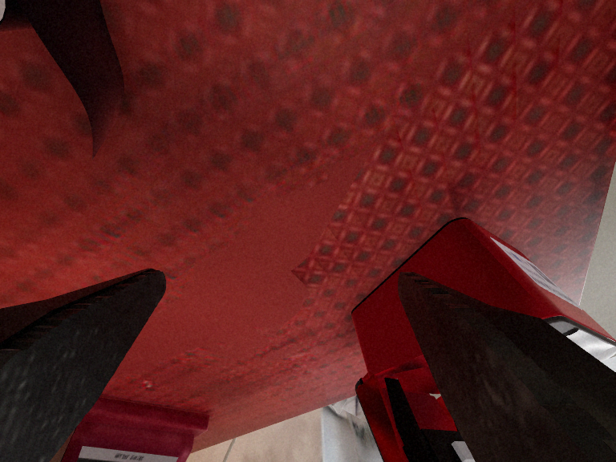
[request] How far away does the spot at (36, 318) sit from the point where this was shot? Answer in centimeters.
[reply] 5 cm
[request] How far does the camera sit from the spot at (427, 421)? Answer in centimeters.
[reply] 26 cm
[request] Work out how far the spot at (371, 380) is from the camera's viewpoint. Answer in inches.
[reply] 9 in
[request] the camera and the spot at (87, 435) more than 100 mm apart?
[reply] Yes
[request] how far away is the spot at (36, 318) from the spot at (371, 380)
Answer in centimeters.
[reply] 25 cm
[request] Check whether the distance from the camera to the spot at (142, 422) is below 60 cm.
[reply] Yes
